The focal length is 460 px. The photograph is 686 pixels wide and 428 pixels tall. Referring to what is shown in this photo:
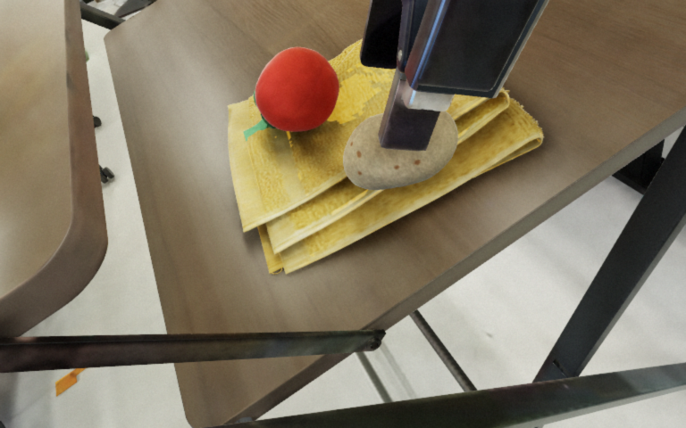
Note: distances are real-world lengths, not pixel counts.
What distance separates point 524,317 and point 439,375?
204mm

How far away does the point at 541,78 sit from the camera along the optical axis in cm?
28.8

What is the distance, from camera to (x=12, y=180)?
0.583 feet

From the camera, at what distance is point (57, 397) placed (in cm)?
124.9

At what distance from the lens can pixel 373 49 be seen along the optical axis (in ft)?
0.80

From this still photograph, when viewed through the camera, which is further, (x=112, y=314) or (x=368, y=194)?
(x=112, y=314)

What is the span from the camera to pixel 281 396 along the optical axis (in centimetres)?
23.5

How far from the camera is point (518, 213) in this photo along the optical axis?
23.6 cm

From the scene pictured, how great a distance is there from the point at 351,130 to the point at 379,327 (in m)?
0.13

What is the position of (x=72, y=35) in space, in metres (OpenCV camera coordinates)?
(-0.165, -0.109, 0.282)

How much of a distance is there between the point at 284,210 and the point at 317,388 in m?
0.80

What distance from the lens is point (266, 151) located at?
30.9 centimetres

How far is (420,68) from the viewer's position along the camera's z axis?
14.6cm

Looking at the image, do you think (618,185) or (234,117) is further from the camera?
(618,185)

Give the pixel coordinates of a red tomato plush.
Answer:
(299, 78)

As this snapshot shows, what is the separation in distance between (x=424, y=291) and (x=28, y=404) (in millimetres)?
1466

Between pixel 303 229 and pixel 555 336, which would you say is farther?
pixel 555 336

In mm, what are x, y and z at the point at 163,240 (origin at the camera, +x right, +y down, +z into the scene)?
(-128, 19, 330)
